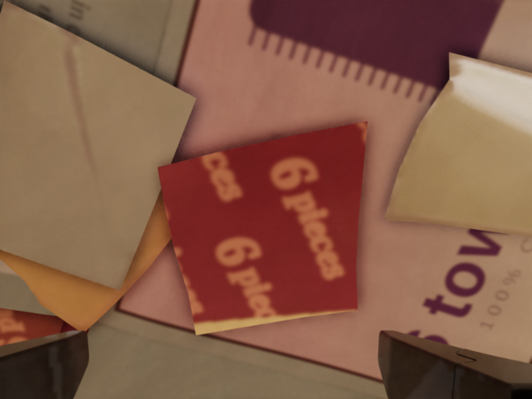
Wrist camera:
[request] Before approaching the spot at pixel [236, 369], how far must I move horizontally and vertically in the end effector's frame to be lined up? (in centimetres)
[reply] The alignment correction needed for the spot at pixel [236, 369] in the gripper frame is 0.3 centimetres to the left and 5.3 centimetres down.
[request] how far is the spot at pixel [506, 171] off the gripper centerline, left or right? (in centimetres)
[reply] About 10.3 centimetres to the right, I think.
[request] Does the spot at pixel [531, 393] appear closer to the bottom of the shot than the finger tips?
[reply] Yes.
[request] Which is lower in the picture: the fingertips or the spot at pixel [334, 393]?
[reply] In the picture, the spot at pixel [334, 393] appears lower than the fingertips.
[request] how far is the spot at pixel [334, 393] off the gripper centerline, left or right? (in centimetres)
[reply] About 4.1 centimetres to the right, I think.
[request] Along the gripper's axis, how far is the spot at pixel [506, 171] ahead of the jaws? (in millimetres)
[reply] 62 millimetres along the approach axis.
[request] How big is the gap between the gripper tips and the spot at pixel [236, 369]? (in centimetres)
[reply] The fingertips are 9.1 centimetres from the spot at pixel [236, 369].
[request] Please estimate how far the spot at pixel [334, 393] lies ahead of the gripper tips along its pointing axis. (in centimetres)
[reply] Still 7.8 centimetres.
